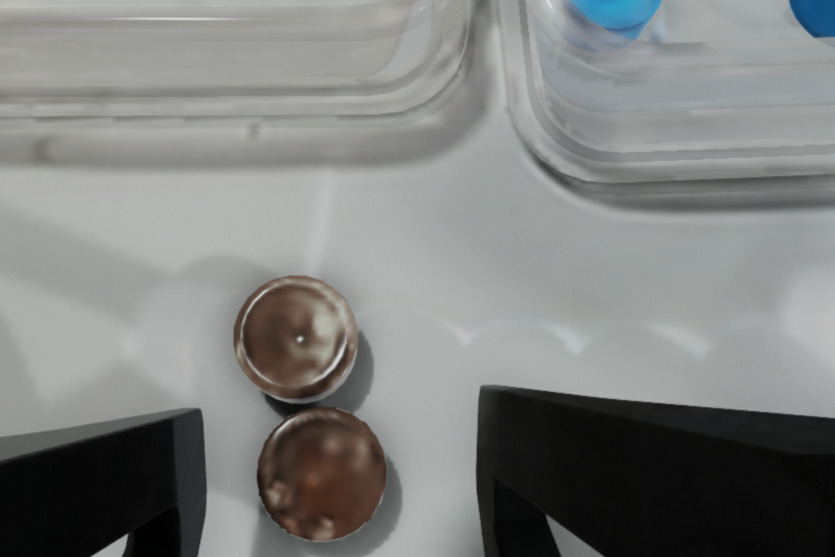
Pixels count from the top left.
left or right of the jaws: the point at (450, 191)
Right
What's the horizontal offset of the point at (437, 494) from the tool tip in this view?
Right 0.015 m
Q: fingertip offset to the brown disc near (305, 491) in gripper frame?
Left 0.006 m; down 0.014 m; forward 0.012 m
side-to-side offset of the point at (392, 224) from fingertips
Right 0.008 m
how far till the fingertips are even with the point at (450, 191)
0.049 m
How far must you still advance to be level with the point at (437, 494)?
0.023 m
